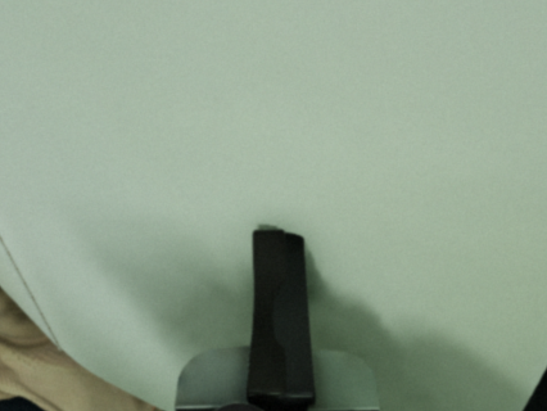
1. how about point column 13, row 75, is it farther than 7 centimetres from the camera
Yes.
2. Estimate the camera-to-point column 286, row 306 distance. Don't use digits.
Eleven centimetres.
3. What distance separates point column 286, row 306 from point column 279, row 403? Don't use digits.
Two centimetres.
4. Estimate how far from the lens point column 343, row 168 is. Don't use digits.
Ten centimetres.
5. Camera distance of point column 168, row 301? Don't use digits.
Seventeen centimetres.
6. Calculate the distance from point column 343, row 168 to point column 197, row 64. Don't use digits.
Three centimetres.
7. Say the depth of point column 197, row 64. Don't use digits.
Ten centimetres.
